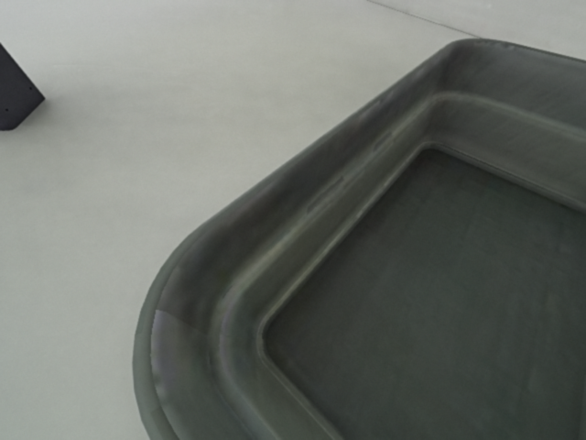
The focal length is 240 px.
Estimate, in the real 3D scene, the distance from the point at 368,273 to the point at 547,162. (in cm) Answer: 10.4 cm
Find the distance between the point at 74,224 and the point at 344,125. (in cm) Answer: 11.9 cm
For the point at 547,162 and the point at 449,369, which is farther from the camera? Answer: The point at 547,162
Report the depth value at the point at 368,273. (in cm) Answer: 9.1 cm
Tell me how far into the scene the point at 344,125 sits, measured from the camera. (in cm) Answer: 6.5 cm
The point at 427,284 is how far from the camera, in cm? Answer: 8.9 cm
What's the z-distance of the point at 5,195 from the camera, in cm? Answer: 11.3 cm
